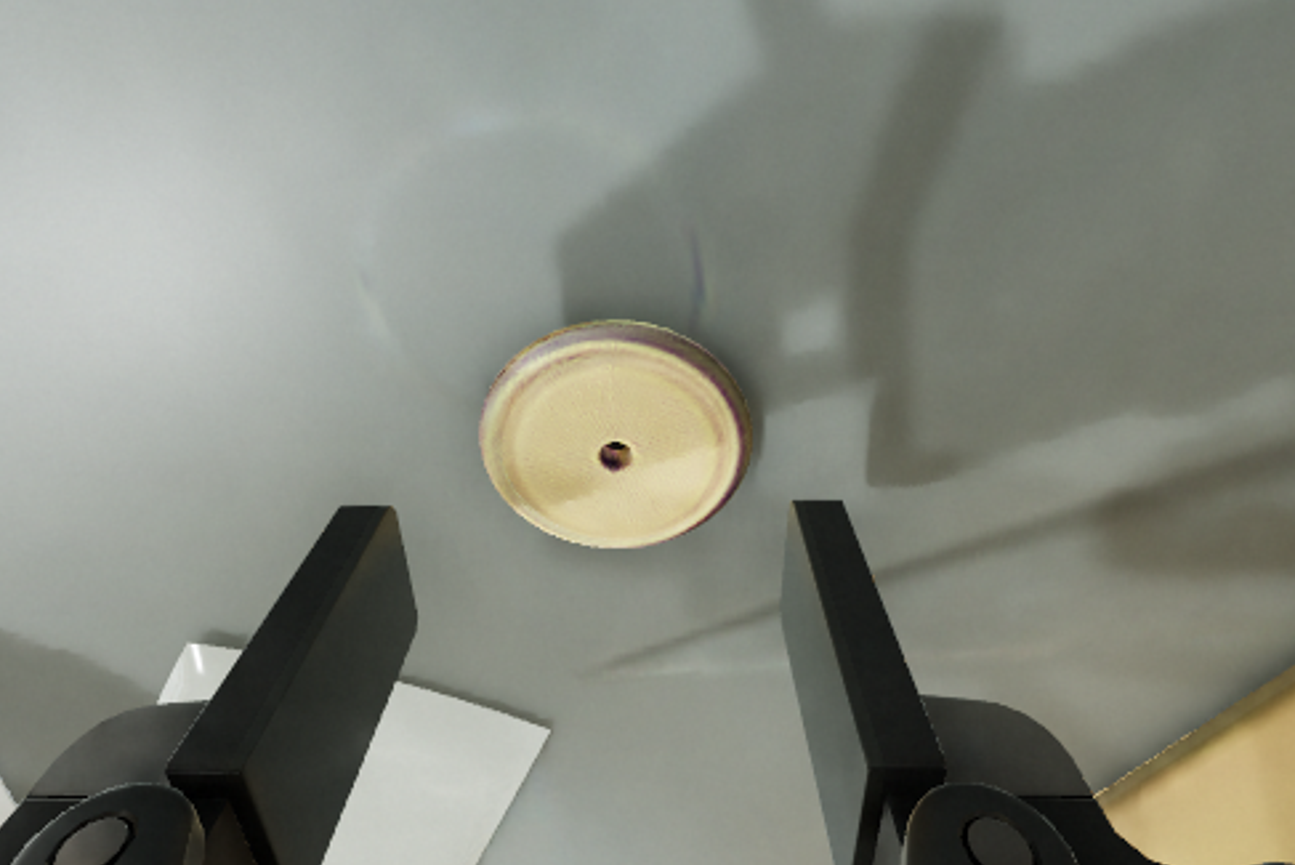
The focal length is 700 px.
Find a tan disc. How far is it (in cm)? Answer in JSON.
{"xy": [690, 392], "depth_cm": 10.0}
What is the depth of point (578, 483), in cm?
10.8
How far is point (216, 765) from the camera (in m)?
0.059
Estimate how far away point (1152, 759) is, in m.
0.151
